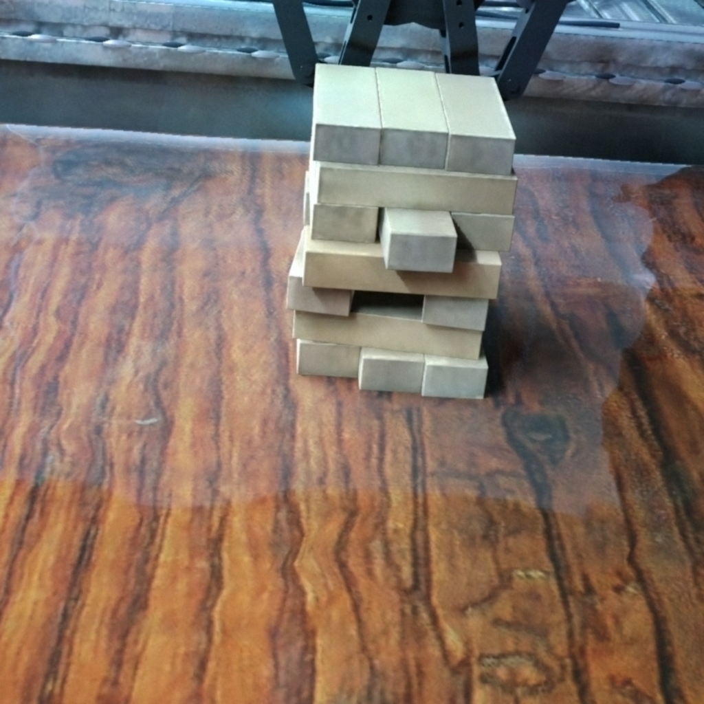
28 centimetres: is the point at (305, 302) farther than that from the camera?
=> yes
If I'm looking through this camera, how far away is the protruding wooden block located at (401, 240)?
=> 49.0 centimetres, roughly.
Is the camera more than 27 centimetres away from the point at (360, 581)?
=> yes
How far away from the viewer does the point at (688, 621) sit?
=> I'd say 42.6 centimetres.
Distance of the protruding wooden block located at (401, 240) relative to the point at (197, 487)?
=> About 11.5 centimetres apart.
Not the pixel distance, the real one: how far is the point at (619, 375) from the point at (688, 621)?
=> Straight line: 15.8 centimetres.
